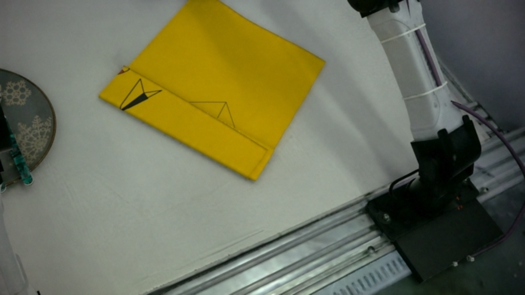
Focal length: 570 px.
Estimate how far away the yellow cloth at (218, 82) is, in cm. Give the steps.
Real size ≈ 27.5 cm
Edge pixels: (149, 43), (290, 123)
Apparent size = √((290 − 149)² + (123 − 43)²) = 162 px
Depth = focal length × real size / apparent size = 570 × 27.5 / 162 = 96.8 cm
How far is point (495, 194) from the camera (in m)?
0.967
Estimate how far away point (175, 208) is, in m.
0.815
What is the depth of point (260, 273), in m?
0.790
